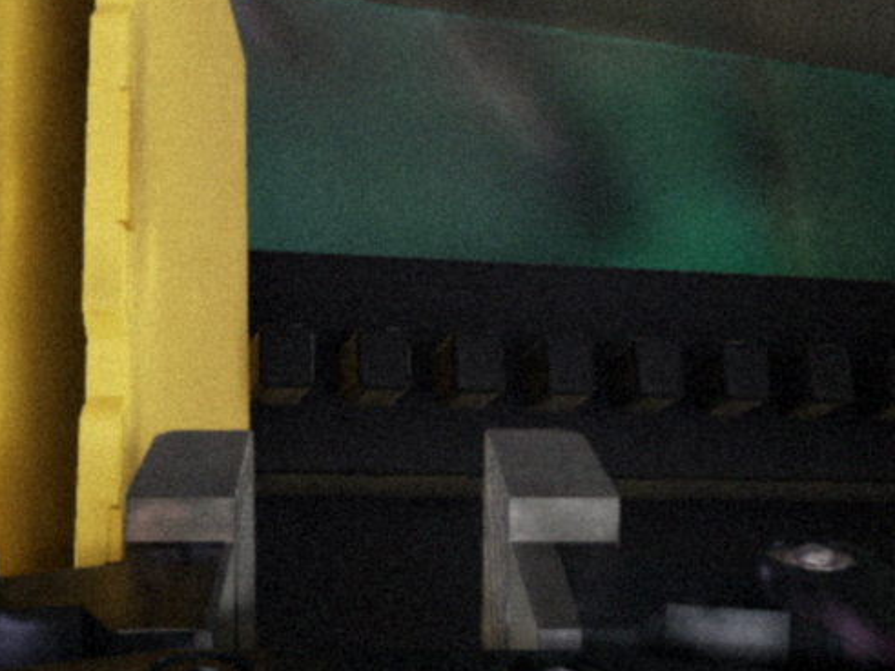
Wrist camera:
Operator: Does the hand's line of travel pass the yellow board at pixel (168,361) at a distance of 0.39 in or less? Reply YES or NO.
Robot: NO
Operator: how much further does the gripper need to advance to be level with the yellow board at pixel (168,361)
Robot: 5.4 cm
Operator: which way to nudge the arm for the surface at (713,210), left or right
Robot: right
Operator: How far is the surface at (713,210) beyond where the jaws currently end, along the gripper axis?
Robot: 20.2 cm
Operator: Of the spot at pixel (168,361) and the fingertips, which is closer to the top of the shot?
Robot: the spot at pixel (168,361)
